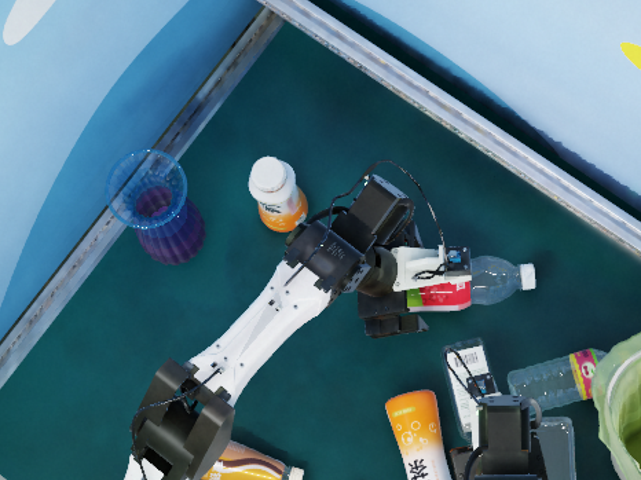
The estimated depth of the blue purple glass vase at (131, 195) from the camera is 2.46 m.
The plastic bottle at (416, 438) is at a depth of 2.50 m.
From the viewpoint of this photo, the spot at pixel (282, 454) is 2.56 m away.
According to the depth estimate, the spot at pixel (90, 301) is 2.63 m from the camera.
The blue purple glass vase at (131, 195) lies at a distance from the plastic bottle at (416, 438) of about 0.44 m.
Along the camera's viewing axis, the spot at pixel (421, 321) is 2.49 m out.
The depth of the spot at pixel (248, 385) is 2.59 m.
